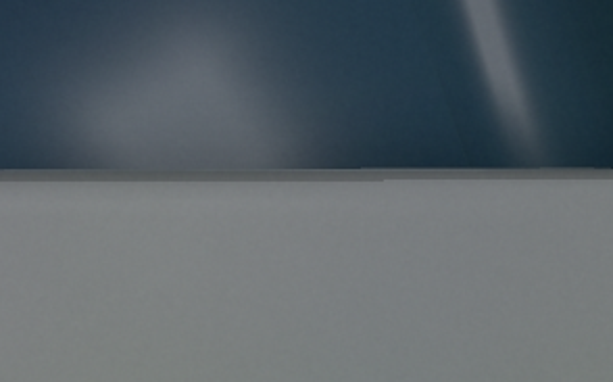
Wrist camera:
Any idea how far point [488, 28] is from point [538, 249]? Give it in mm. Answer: Roughly 34 millimeters.
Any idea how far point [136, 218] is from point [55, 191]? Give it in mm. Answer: Roughly 8 millimeters.
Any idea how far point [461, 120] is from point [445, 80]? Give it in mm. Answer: Roughly 5 millimeters.
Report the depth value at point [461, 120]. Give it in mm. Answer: It's roughly 85 millimeters from the lens.
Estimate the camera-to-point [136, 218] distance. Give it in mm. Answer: Roughly 60 millimeters from the viewpoint.
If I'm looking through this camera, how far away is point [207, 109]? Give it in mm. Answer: It's about 83 millimeters away.
